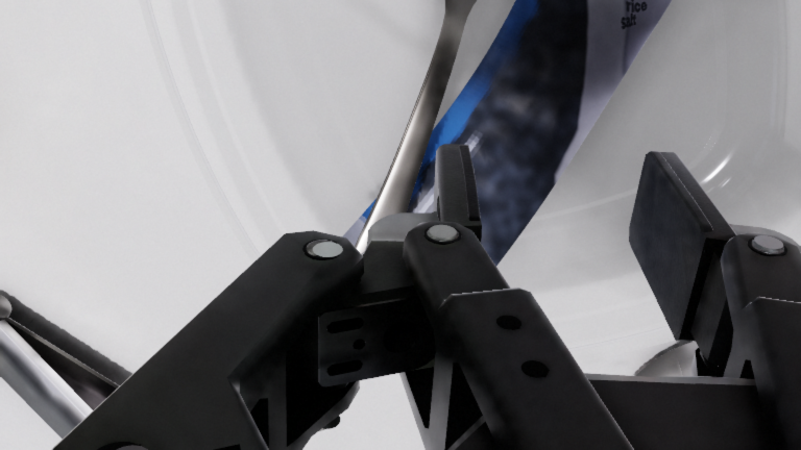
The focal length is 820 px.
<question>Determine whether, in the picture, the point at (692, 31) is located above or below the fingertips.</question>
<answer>The point at (692, 31) appears above the fingertips in the picture.</answer>
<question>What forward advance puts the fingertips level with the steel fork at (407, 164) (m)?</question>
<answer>0.045 metres from the fingertips.</answer>
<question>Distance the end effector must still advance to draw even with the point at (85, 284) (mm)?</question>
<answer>About 92 millimetres, forward only.</answer>
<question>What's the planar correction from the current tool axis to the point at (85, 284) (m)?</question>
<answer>The alignment correction needed for the point at (85, 284) in the gripper's own frame is 0.145 metres to the left and 0.085 metres down.</answer>
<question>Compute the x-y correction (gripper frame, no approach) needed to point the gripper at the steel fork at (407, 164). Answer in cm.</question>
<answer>To center the steel fork at (407, 164) on the tool axis, the gripper moves 2.9 centimetres to the left and 1.5 centimetres down.</answer>
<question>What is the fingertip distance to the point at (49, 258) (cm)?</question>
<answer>19.6 centimetres in a straight line.</answer>
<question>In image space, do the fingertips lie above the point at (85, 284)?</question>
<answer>Yes.</answer>
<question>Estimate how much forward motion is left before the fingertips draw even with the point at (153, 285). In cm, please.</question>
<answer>Roughly 9.0 centimetres.</answer>
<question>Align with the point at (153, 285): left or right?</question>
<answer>Easy: left.</answer>
